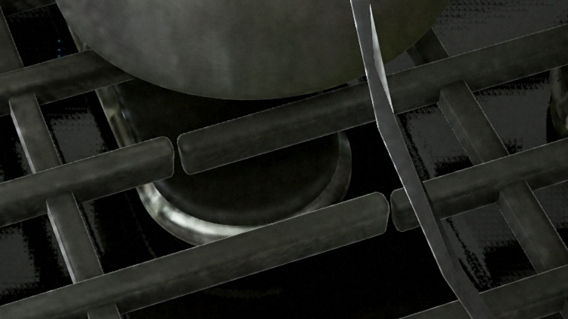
Input: i need the depth for the spot at pixel (193,24)
Reply in plain English.
Output: Estimated at 596 mm.
Input: distance from camera to the grate at (56,77)? Reply in plain English.
Output: I'd estimate 647 mm.
Input: Estimate the real-world distance between the grate at (56,77) and the spot at pixel (146,76). Reply in plain English.
Output: Just about 36 mm.
Input: The spot at pixel (146,76) — depth? Reply in plain English.
Output: The spot at pixel (146,76) sits about 633 mm away.
Input: please estimate depth for the spot at pixel (22,148)
Reply in plain English.
Output: I'd say 715 mm.
Input: Straight-line distance, the spot at pixel (446,151) to the spot at pixel (22,148)? Reply in plain English.
Output: Approximately 169 mm.
Input: Tell me the distance from the viewpoint to the spot at pixel (446,151). Reply in plain English.
Output: It's roughly 709 mm from the lens.
